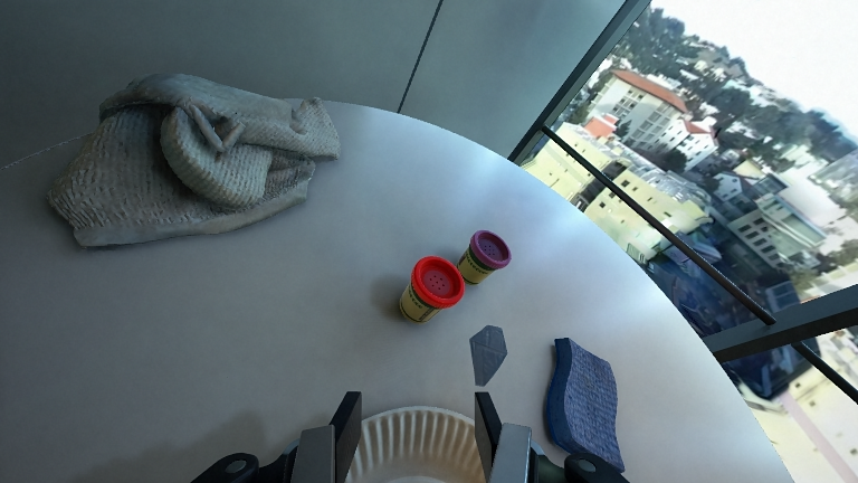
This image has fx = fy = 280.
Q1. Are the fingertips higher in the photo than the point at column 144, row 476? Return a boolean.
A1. True

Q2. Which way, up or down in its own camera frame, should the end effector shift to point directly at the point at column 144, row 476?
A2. Down

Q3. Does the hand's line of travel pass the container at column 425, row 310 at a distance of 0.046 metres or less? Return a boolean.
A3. True

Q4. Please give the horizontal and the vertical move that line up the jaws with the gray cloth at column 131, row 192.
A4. 0.232 metres to the left, then 0.124 metres up

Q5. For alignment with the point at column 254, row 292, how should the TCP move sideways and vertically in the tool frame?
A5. 0.139 metres to the left, then 0.044 metres up

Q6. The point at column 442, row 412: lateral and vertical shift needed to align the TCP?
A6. 0.016 metres to the right, then 0.046 metres down

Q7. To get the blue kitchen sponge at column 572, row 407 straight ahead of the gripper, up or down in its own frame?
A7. Down

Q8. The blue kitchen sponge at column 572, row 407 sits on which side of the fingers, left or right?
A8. Right

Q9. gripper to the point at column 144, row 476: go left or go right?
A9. Left

